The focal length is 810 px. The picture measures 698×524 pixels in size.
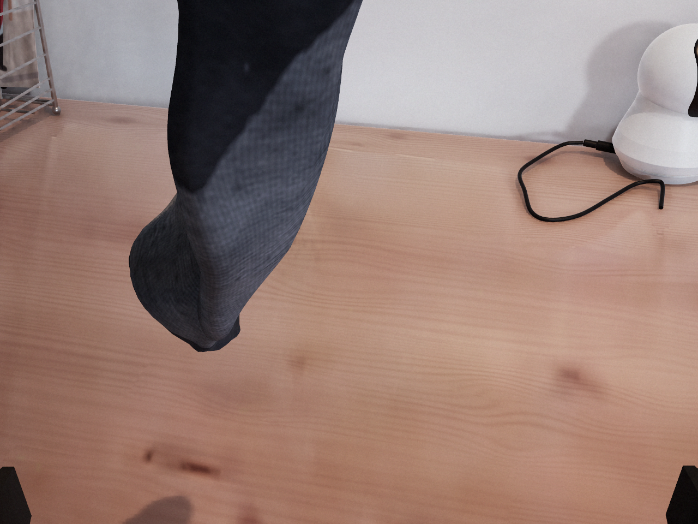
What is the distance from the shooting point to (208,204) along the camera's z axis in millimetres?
150

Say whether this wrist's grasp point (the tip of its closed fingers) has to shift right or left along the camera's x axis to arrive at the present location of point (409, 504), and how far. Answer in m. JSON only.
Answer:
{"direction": "right", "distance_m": 0.027}

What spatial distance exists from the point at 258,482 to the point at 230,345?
0.349 feet

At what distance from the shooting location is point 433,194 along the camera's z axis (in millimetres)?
623

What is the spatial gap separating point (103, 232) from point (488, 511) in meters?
0.34

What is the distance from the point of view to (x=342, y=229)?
0.58 m

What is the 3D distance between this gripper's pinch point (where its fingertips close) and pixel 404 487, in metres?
0.27

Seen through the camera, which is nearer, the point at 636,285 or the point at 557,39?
the point at 636,285

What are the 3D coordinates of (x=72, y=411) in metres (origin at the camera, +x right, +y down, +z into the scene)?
(-0.142, 0.076, 0.416)

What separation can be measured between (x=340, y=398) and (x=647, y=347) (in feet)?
0.59

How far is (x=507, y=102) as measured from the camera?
72.2cm

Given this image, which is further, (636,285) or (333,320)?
(636,285)

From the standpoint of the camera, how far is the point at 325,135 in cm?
15.9

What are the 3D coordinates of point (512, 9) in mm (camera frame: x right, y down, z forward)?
(137, -211, 681)

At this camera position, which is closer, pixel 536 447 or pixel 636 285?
pixel 536 447

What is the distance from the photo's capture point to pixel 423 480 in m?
0.38

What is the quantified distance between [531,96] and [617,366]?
1.104ft

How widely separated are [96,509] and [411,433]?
150 mm

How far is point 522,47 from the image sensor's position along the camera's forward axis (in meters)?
0.69

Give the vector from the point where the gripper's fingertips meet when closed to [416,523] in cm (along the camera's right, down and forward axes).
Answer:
(2.9, 8.2, 24.3)

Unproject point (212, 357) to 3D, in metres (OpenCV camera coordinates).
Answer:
(-0.076, 0.053, 0.454)

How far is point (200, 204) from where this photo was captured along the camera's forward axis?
149 millimetres

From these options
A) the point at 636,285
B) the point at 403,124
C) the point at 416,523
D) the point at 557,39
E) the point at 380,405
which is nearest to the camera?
the point at 416,523

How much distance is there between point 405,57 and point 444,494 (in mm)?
457

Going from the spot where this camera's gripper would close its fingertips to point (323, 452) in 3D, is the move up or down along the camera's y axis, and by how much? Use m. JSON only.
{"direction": "down", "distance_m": 0.059}

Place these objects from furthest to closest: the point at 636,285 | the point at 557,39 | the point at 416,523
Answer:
1. the point at 557,39
2. the point at 636,285
3. the point at 416,523

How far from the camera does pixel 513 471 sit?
14.95 inches
